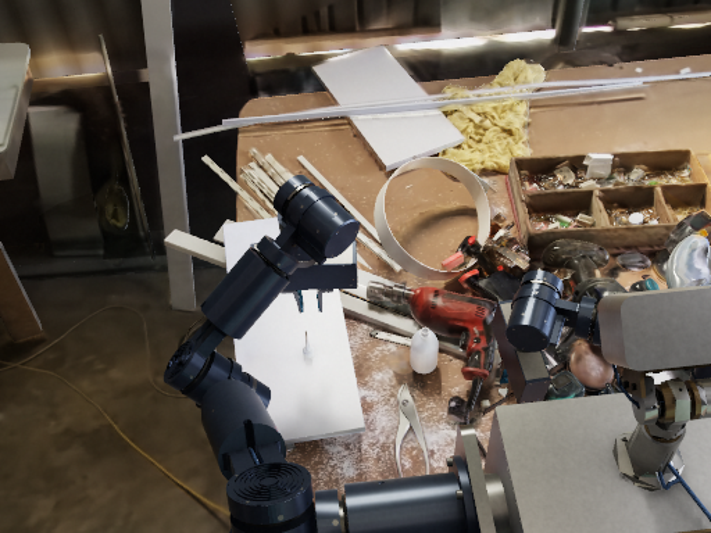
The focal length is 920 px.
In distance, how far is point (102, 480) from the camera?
2423mm

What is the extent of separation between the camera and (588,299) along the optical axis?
4.372 ft

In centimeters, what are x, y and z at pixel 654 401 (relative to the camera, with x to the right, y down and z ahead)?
(27.7, 12.5, 85.2)

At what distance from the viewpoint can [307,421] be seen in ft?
5.006

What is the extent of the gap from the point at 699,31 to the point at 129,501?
2.068m

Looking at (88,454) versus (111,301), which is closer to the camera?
(88,454)

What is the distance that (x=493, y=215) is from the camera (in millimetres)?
1909

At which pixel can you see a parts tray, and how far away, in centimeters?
(611,242), 180.6 centimeters

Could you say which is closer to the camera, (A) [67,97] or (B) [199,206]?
(A) [67,97]

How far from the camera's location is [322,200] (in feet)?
3.991

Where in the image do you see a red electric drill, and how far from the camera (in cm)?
(449, 307), 167.8 cm

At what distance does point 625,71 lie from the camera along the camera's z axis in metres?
2.184

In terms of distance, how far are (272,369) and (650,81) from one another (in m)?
1.183

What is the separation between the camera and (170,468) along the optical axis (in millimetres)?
2439

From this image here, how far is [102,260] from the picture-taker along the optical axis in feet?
9.456

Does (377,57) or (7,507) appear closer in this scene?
(377,57)

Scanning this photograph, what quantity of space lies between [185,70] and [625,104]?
1172 mm

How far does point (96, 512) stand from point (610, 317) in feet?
6.063

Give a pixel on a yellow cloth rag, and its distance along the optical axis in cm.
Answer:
(495,147), 200.2 cm

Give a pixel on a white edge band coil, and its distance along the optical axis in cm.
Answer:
(388, 242), 174.4 cm

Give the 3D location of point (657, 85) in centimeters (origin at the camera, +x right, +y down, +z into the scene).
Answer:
(70.5, -42.3, 214.9)

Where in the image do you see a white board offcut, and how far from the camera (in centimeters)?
[350, 74], 217.6 centimeters
